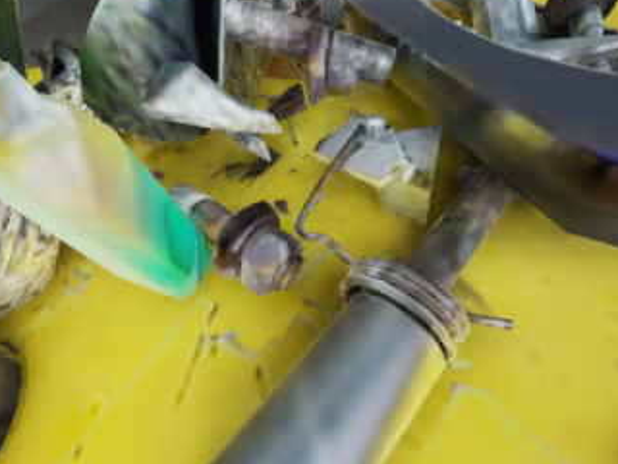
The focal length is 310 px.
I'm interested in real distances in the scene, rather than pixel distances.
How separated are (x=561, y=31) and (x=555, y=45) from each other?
0.109 feet

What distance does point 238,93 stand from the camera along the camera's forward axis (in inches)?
5.92

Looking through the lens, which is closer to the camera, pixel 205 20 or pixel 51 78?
pixel 205 20

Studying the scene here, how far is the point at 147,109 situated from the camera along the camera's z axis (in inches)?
3.34

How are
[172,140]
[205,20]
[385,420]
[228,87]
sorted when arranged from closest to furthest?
[385,420]
[205,20]
[172,140]
[228,87]

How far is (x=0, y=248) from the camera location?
0.102 m

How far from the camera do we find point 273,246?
0.297 feet

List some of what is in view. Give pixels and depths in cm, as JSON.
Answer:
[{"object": "silver metal clamp", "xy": [510, 22], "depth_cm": 12.6}, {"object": "small bottle", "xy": [4, 140], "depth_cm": 5.6}, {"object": "grey metal tube handle", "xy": [298, 453], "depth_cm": 5.5}]

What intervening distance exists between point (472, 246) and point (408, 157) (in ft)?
0.114

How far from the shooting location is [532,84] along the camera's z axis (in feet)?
0.252

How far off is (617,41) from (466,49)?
0.059 metres

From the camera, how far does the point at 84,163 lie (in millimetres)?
65

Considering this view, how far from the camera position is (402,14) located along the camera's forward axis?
0.361ft

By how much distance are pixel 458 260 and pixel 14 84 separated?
107mm

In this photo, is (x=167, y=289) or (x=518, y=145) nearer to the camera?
(x=518, y=145)

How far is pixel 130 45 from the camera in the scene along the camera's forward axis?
8.7 cm

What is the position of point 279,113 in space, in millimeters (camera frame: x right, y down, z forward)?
(-13, -49, 126)

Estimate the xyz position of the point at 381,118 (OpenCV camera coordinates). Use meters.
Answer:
(0.023, -0.037, 0.103)
